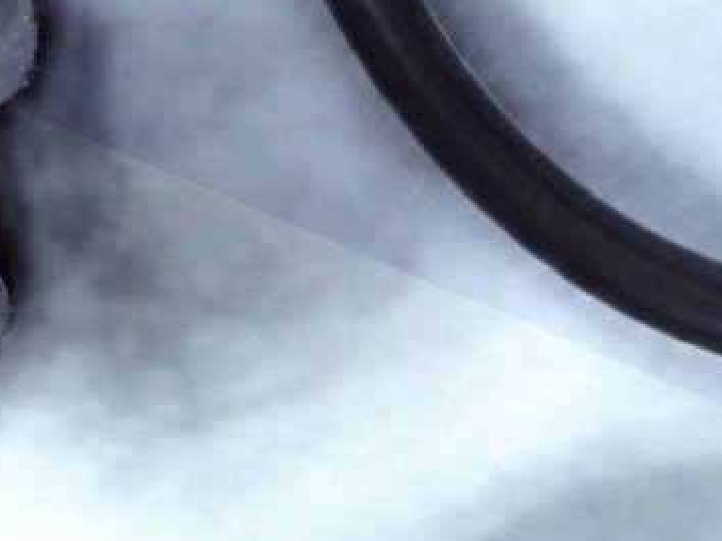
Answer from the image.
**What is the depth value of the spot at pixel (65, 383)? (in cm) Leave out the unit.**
11.4

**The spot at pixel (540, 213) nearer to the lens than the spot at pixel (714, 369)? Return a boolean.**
True

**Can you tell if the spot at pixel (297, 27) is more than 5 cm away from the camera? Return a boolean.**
True

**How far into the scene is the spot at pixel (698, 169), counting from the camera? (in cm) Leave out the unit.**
10.0

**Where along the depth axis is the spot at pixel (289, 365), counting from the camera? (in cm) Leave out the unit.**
11.2

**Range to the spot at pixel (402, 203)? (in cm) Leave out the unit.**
10.3

